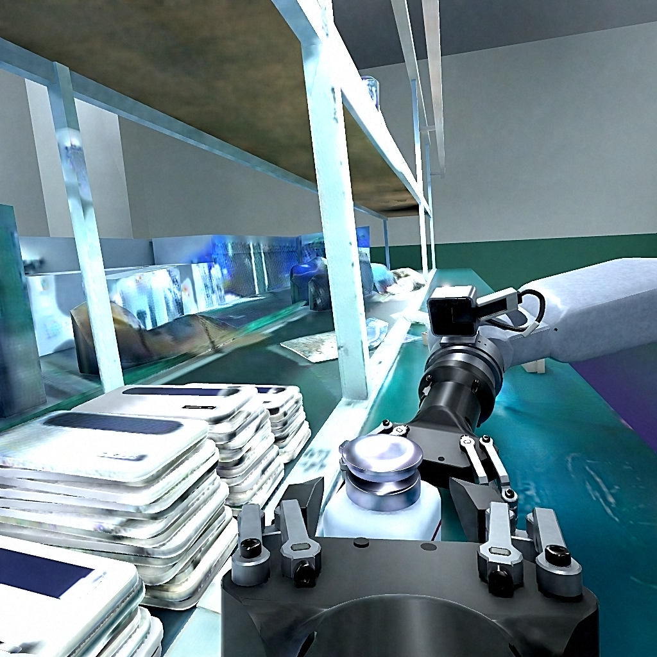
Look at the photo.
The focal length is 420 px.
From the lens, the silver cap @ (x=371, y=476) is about 8.2 inches away.
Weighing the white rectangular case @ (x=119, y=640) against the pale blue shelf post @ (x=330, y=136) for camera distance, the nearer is the white rectangular case.
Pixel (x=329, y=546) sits 5.0 inches from the camera.
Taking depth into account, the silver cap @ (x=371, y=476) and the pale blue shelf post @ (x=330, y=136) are 18.8 inches apart.
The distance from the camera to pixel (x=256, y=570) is 4.2 inches.
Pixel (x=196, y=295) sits 75.3 inches from the camera.
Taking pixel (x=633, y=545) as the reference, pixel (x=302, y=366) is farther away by 21.2 inches.
